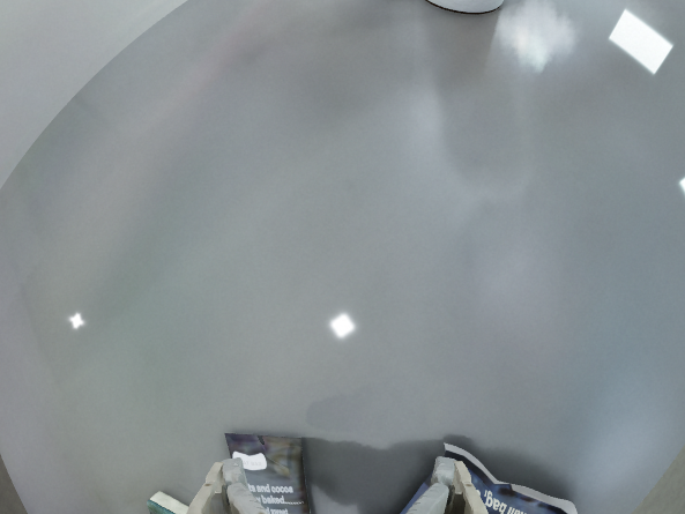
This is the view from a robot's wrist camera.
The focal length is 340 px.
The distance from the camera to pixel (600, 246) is 250 mm.
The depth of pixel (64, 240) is 339 mm.
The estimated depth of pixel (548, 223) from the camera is 263 mm.
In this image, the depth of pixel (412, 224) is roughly 280 mm.
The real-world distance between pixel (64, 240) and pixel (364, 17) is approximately 472 mm.
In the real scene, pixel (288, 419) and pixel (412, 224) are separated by 190 mm, point to point.
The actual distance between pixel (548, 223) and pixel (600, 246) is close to 58 mm.
